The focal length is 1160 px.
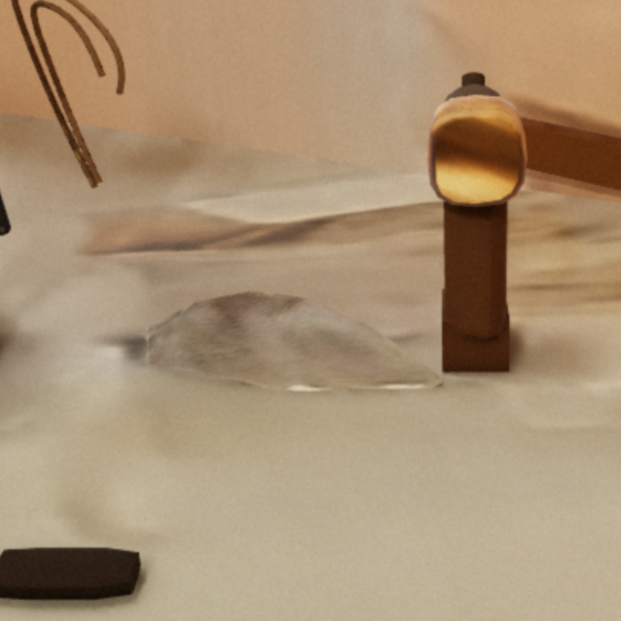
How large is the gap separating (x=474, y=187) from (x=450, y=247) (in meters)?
0.07

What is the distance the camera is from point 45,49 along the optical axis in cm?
104.4

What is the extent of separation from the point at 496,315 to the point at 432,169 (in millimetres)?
127

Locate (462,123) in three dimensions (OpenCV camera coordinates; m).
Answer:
(0.102, -0.125, 0.773)

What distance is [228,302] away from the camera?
933mm

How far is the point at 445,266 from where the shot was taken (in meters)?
0.85

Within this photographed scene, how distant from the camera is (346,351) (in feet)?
2.90

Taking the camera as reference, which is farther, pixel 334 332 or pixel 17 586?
pixel 334 332

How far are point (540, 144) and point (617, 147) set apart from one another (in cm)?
7.9

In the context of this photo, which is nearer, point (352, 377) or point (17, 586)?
point (17, 586)

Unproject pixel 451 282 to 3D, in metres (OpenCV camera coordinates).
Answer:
(0.103, -0.021, 0.847)

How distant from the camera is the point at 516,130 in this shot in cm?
77.3

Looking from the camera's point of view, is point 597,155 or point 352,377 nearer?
point 352,377

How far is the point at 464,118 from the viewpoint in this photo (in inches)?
30.45

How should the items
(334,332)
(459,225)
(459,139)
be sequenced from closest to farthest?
1. (459,139)
2. (459,225)
3. (334,332)

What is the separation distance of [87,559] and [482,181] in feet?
1.16

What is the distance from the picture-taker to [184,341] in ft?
3.00

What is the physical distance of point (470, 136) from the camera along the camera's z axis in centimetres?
77.4

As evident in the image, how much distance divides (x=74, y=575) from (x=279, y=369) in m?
0.27

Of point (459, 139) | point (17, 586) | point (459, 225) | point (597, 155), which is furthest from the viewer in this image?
point (597, 155)

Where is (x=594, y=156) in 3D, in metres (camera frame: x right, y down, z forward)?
(0.281, -0.152, 1.146)

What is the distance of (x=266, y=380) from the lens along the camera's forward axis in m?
0.88

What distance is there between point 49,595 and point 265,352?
0.957 ft
